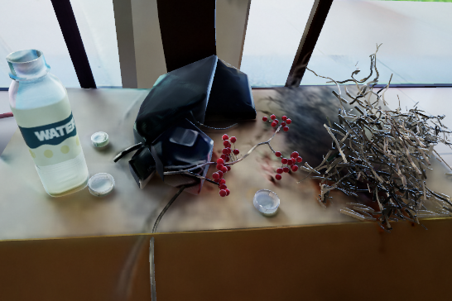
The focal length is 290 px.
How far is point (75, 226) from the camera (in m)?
0.385
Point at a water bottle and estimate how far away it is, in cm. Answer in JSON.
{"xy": [45, 129], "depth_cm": 34.0}
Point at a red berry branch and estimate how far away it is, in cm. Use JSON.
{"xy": [227, 145], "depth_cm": 45.1}
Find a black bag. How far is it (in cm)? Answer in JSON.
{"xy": [192, 82], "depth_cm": 57.7}
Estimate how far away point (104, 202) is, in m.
0.419
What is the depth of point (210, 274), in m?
0.387
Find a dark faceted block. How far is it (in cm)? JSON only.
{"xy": [178, 153], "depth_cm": 44.4}
